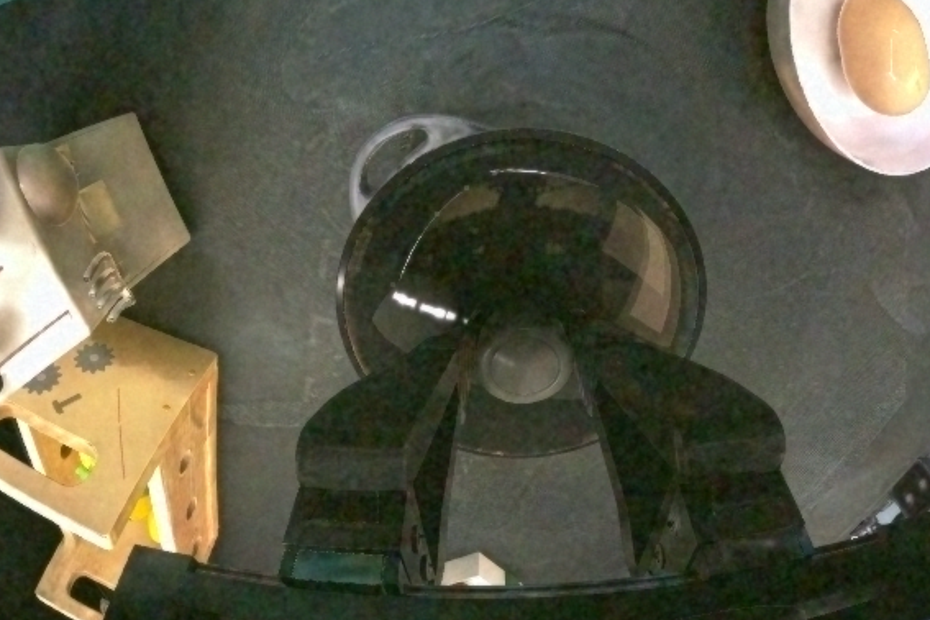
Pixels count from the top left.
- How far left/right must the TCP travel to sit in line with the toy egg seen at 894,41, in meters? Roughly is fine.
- right by 0.14 m
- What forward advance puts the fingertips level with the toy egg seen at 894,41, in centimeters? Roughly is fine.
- around 5 cm
